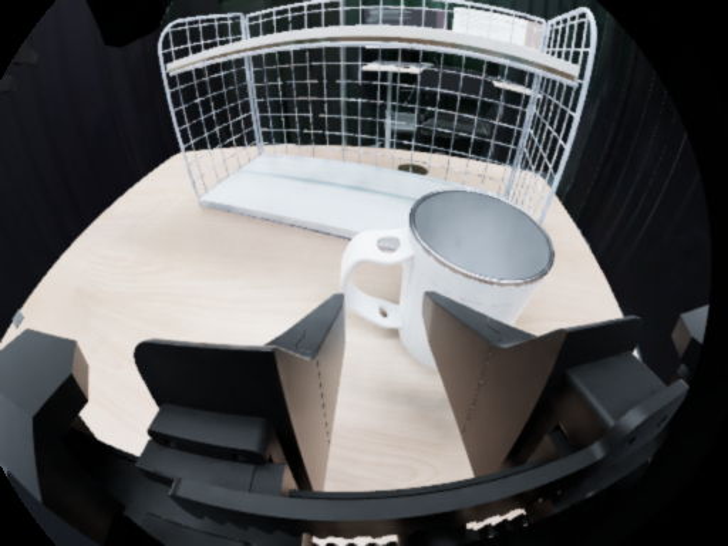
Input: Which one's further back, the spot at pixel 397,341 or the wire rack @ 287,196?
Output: The wire rack @ 287,196.
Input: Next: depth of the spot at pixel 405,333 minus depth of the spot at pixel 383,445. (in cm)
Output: 3.4 cm.
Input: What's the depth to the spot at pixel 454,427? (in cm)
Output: 16.1 cm.
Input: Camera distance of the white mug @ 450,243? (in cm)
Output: 20.1 cm.
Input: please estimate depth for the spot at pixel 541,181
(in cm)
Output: 42.7 cm.
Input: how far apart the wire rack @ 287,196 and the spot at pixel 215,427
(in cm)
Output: 31.8 cm.
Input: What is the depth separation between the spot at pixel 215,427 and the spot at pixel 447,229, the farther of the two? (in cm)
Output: 15.3 cm.
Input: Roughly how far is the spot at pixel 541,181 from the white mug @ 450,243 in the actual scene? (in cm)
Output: 37.3 cm.
